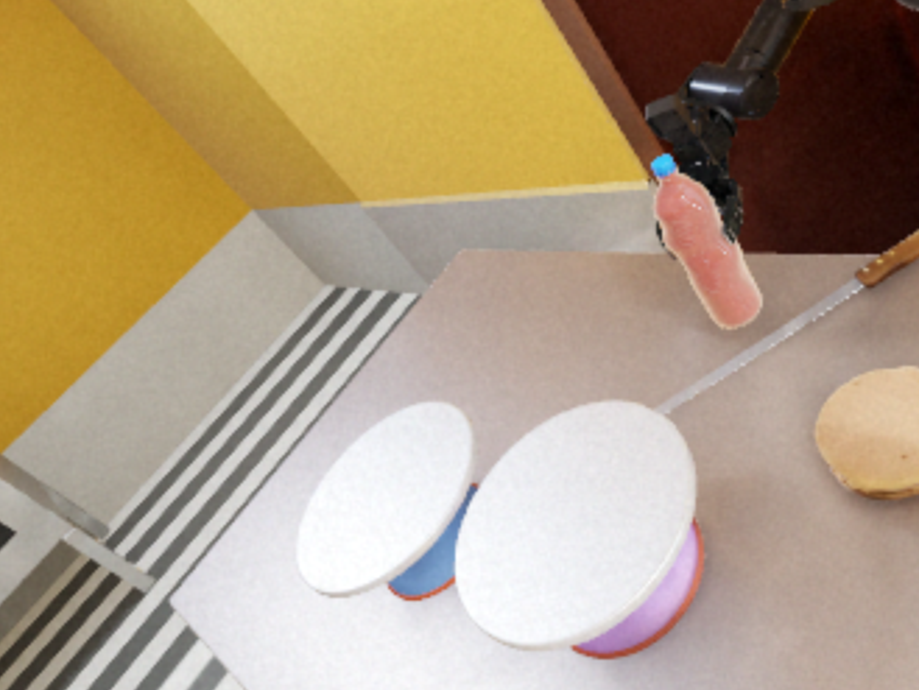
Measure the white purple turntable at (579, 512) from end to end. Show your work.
Real size ≈ 28.6 cm
Endpoints: (579, 405), (579, 652)
Apparent size = 652 - 405 = 247 px
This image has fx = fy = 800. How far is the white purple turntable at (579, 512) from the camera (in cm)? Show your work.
Distance = focal length * real size / apparent size = 800 * 28.6 / 247 = 92.6 cm
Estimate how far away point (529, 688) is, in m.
0.93
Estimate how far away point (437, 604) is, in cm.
110.1
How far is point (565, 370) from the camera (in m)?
1.32
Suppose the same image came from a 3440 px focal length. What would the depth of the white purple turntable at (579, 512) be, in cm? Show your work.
Distance = focal length * real size / apparent size = 3440 * 28.6 / 247 = 398.3 cm
